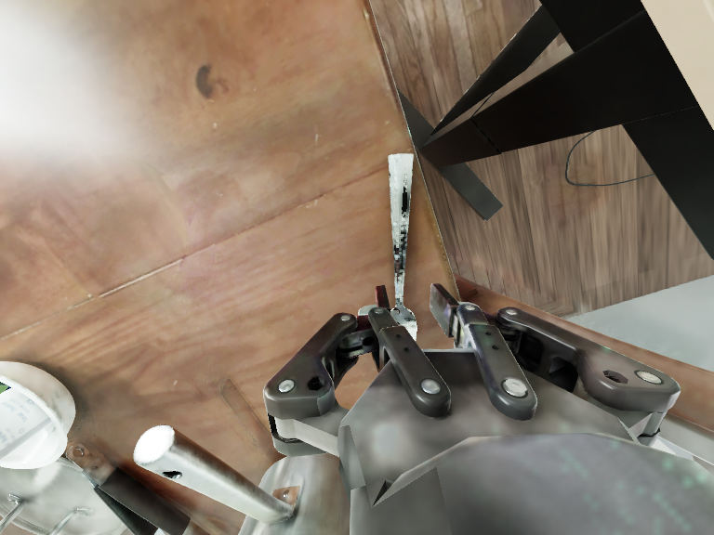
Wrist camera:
Is the silver fork @ x=403, y=171 or the spot at x=700, y=435 the nearer one?
A. the silver fork @ x=403, y=171 B. the spot at x=700, y=435
B. the spot at x=700, y=435

Distance of the spot at x=383, y=26 from the lens?
A. 735 mm B. 3519 mm C. 2087 mm D. 1238 mm
A. 735 mm

Can you tell how far the spot at x=400, y=369 is from the camera?
A. 79 mm B. 118 mm
A. 79 mm

How much distance lies between the spot at x=573, y=502 and the silver fork @ x=403, y=171, point to point?
A. 173 mm B. 267 mm
A. 173 mm

Give me the range from the camera to the spot at x=573, y=502.
A. 45 mm B. 30 mm
B. 30 mm

Which one is more in the foreground, the spot at x=445, y=362 or the spot at x=195, y=48?
A. the spot at x=195, y=48 B. the spot at x=445, y=362
B. the spot at x=445, y=362

dist the spot at x=445, y=362 to the spot at x=700, y=435?
A. 181 mm B. 113 mm C. 71 mm
B. 113 mm

